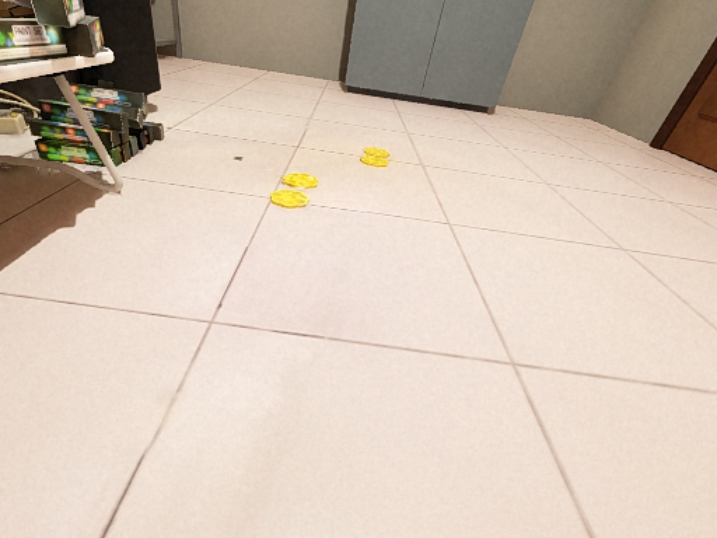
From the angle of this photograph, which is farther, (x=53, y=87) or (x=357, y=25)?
(x=357, y=25)

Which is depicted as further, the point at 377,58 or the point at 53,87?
the point at 377,58

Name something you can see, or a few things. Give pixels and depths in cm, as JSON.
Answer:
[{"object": "yellow palette", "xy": [293, 198], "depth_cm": 82.5}]

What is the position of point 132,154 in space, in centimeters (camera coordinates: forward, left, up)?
(87.2, 58.4, 30.1)

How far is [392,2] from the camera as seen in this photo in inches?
73.89

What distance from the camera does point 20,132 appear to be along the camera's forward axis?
870mm

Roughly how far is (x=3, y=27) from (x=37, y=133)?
1.519ft

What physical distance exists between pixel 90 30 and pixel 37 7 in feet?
0.33

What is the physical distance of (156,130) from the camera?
986mm

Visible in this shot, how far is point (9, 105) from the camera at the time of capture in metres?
0.91

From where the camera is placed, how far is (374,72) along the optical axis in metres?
2.06

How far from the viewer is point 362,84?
209.3 centimetres

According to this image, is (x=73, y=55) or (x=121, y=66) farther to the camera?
(x=121, y=66)

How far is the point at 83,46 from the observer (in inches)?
19.54

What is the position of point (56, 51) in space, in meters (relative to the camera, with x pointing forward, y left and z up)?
(0.473, 0.432, 0.315)

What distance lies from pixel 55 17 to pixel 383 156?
90.0cm

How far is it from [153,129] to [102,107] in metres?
0.17

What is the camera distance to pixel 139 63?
1063 millimetres
